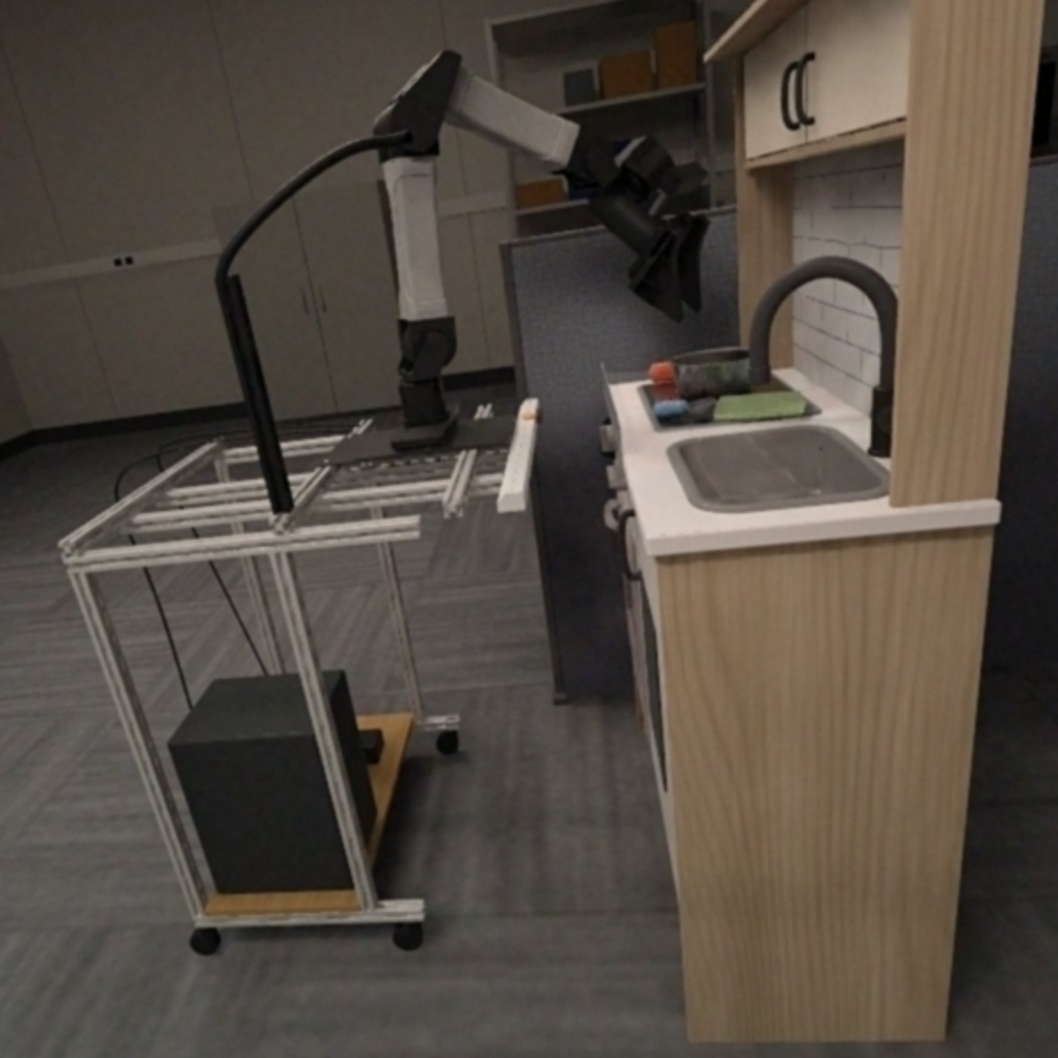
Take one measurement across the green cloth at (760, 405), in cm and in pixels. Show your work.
Actual size ≈ 10.5 cm
Endpoints: (714, 409), (805, 402)
Apparent size = √((805 − 714)² + (409 − 402)²) = 91 px
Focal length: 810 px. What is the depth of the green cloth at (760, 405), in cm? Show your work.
Distance = focal length × actual size / apparent size = 810 × 10.5 / 91 = 93.5 cm
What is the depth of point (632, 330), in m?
1.352
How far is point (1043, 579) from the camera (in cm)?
144.2
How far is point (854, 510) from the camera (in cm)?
68.7
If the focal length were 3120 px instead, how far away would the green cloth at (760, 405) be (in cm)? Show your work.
Distance = focal length × actual size / apparent size = 3120 × 10.5 / 91 = 360.0 cm
